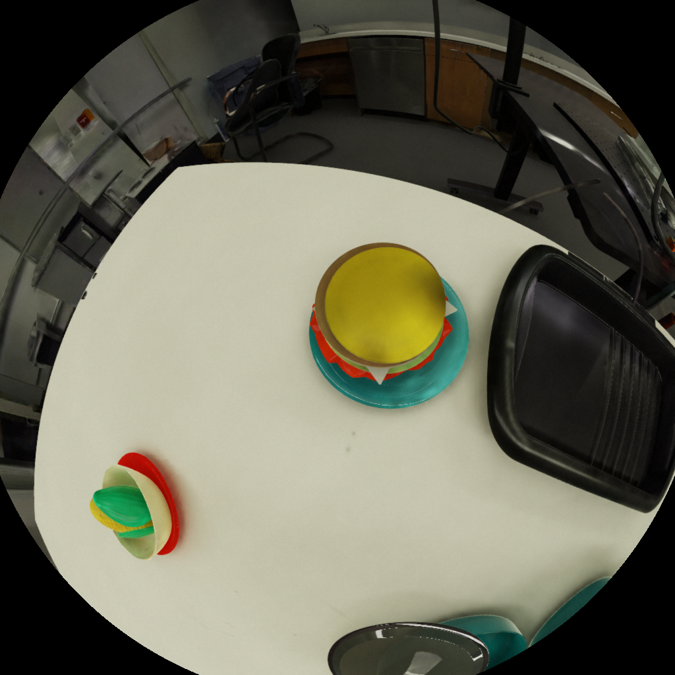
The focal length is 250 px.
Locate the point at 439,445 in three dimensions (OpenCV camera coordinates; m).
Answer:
(0.061, 0.065, 0.133)

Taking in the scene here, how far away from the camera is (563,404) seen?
0.12 meters

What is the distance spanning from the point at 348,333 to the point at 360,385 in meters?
0.04

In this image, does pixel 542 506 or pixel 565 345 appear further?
pixel 565 345

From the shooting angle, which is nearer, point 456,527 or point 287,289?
point 456,527

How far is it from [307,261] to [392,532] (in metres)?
0.20

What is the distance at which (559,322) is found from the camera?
0.14 m

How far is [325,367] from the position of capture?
0.493 feet

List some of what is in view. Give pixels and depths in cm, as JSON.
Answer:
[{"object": "black baking tray", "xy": [553, 320], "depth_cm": 13.9}]

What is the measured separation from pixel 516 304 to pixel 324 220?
0.546 ft

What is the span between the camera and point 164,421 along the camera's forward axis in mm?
169

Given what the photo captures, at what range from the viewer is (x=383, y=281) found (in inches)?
4.49

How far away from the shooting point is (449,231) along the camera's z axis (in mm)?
181

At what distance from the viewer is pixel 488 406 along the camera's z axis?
110 millimetres

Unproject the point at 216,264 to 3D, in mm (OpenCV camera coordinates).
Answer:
(-115, -70, 212)

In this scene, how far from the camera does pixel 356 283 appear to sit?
117mm

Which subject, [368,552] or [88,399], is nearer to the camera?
[368,552]

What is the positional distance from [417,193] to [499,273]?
10.6 centimetres
